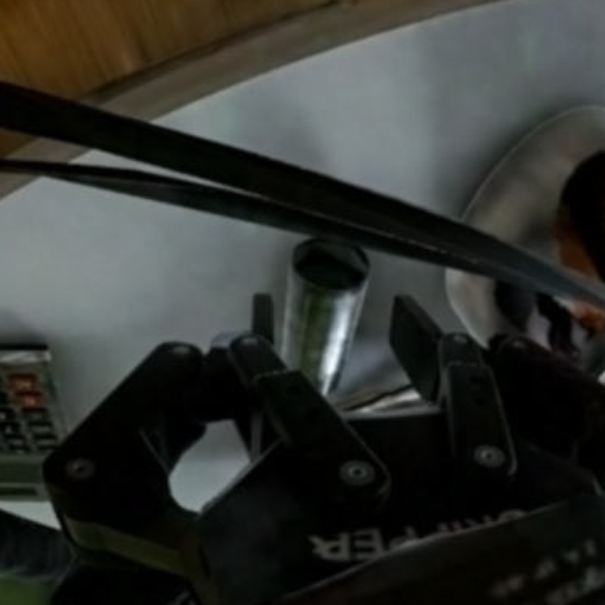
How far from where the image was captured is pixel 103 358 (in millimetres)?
195

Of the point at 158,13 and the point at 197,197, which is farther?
the point at 158,13

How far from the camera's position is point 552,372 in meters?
0.108

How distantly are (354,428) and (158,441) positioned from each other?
45 millimetres

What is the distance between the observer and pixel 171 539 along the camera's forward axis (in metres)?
0.067

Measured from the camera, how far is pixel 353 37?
12.3 cm

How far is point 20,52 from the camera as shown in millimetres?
599

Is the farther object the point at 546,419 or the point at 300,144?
the point at 300,144

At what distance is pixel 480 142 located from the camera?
0.175 metres

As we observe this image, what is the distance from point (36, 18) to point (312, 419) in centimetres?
86.0

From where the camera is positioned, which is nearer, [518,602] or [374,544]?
[518,602]

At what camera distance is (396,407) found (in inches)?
12.22

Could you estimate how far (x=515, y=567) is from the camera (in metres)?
0.033

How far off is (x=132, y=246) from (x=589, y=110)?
21.7cm

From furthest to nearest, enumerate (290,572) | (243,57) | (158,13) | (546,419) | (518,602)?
(158,13) > (243,57) > (546,419) > (290,572) > (518,602)

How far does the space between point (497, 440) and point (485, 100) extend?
142 millimetres

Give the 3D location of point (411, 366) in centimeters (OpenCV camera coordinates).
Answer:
(3.8, 2.3, 14.9)

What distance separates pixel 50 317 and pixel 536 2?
242mm

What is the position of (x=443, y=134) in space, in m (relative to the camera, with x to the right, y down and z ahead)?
(0.059, -0.067, 0.165)

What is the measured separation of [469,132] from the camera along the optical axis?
0.169 metres

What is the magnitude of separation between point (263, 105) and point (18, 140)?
2.836ft

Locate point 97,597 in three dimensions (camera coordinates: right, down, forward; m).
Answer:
(-0.462, 0.727, 0.809)

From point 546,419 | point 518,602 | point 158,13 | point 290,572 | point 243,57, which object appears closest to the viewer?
point 518,602
